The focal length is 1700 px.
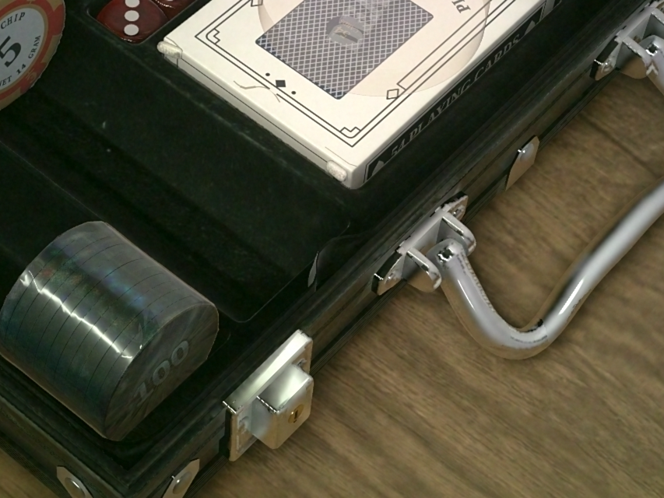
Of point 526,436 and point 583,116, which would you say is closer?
point 526,436

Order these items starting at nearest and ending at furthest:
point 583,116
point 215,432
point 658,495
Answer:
point 215,432
point 658,495
point 583,116

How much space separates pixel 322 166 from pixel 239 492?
0.085m

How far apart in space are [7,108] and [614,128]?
0.165m

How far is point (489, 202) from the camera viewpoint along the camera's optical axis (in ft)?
1.463

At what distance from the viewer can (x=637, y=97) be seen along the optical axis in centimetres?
47.6

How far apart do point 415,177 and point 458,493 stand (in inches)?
3.14

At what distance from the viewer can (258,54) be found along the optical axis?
0.437 m

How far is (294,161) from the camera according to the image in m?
0.423

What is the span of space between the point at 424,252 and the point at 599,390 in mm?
55

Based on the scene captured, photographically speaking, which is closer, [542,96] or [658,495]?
[658,495]

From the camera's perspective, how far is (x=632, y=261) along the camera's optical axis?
44.3cm

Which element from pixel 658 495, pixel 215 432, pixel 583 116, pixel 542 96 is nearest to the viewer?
pixel 215 432

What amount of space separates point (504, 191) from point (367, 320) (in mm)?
57

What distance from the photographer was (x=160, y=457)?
1.200ft

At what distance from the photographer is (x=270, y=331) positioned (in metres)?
0.384

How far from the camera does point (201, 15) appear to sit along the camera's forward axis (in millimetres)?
444

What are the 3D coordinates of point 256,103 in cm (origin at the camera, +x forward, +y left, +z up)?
(42.8, 1.9, 3.7)

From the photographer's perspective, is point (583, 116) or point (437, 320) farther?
point (583, 116)

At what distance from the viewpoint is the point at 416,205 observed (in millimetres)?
408

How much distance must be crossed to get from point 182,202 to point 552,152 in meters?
0.103

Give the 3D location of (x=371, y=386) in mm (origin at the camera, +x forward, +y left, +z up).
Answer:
(416, -10, -34)

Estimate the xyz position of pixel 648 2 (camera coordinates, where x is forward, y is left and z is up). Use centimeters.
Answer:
(45.6, -8.5, 6.6)
